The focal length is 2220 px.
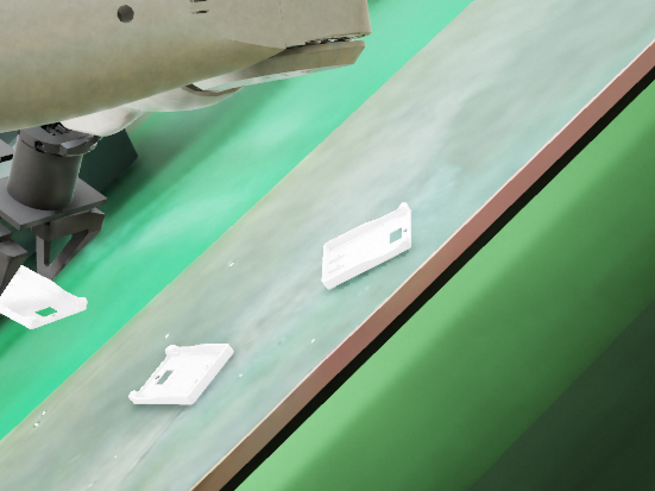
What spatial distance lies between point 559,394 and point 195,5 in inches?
70.79

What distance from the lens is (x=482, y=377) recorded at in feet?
10.472

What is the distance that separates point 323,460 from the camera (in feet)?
10.677

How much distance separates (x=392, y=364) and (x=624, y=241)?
397 millimetres

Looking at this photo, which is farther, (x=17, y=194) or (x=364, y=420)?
(x=364, y=420)

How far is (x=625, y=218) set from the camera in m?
3.317

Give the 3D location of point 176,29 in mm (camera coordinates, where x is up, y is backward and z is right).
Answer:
(129, -1321, -90)

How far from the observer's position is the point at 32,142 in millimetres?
1837

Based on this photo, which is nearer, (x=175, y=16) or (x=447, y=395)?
(x=175, y=16)

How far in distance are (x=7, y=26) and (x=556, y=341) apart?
1.970 m

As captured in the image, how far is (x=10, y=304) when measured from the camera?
6.311 ft

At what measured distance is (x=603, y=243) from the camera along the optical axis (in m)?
3.297

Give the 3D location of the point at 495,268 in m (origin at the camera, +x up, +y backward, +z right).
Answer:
(-0.035, -3.418, 0.258)

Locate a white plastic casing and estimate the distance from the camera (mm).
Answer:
(31,284), 1965 mm

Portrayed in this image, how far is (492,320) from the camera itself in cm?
330.0

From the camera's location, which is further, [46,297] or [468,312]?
[468,312]

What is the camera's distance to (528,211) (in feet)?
11.485

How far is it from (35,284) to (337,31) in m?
0.650
